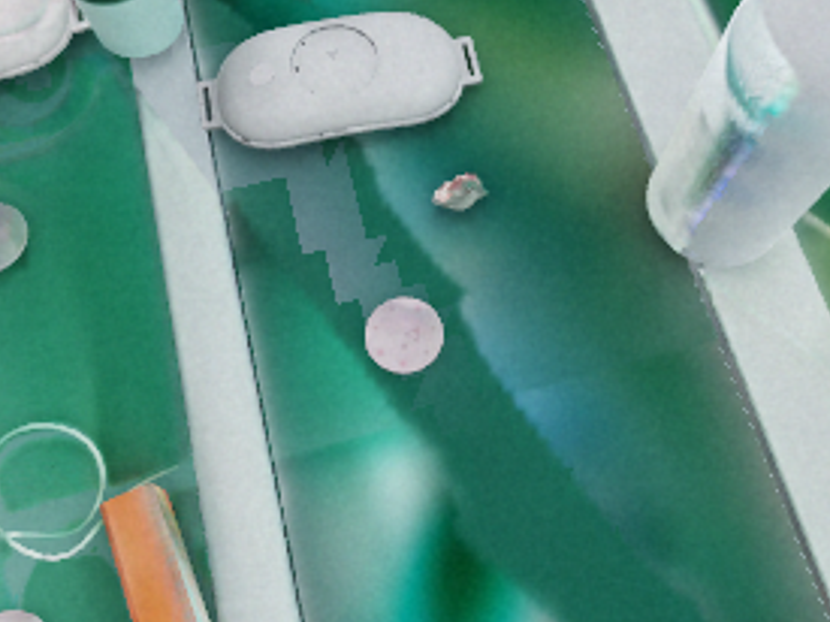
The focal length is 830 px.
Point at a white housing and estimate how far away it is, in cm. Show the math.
Location: (279, 107)
Edge pixels: (326, 18), (347, 135)
Apparent size = √((347 - 326)² + (135 - 18)²) = 119 px
Physical size ≈ 8.7 cm
Depth = focal length · physical size / apparent size = 830 · 8.7 / 119 = 60.7 cm
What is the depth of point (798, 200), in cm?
46.2
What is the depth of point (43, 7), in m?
0.57
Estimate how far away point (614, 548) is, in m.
0.49
